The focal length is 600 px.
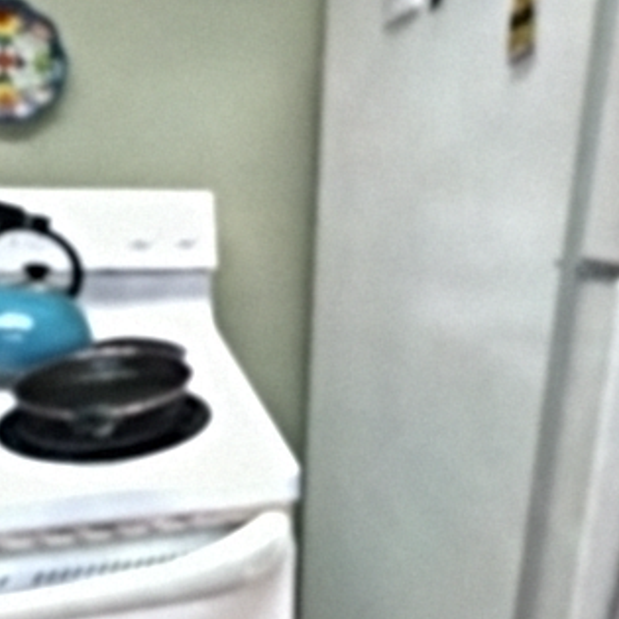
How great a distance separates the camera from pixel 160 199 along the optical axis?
40.70 inches

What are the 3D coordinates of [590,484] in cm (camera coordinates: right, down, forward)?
(23.2, 14.8, 53.1)

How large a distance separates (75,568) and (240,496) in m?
0.168

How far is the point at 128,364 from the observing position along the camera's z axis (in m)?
0.766

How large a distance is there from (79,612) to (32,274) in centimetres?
47.1

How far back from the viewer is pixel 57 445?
591 millimetres

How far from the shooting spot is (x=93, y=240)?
0.988 metres

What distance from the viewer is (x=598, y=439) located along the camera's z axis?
0.522m

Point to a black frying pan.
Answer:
(114, 407)

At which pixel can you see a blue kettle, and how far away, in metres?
(0,338), 0.695 metres

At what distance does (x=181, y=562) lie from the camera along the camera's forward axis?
0.521 m

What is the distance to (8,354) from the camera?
27.64 inches

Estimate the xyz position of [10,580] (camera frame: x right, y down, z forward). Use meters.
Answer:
(-0.278, 0.247, 0.525)

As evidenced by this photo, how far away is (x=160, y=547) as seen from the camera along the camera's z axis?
22.55 inches
